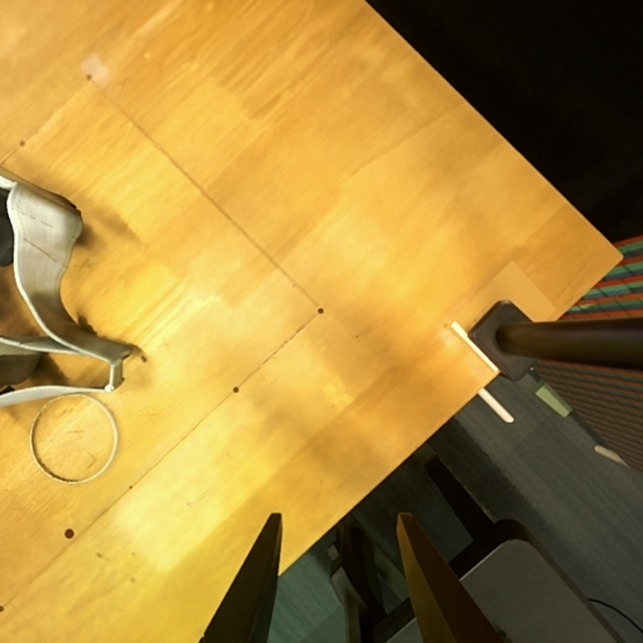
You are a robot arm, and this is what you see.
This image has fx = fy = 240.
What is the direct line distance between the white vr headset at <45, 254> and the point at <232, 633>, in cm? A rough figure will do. 24 cm
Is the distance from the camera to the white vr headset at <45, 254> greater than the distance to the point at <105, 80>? no
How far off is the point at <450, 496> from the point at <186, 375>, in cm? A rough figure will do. 91 cm
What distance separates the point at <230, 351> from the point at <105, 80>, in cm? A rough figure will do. 28 cm
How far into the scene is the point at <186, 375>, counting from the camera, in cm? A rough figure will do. 21 cm
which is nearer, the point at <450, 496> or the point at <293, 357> the point at <293, 357>
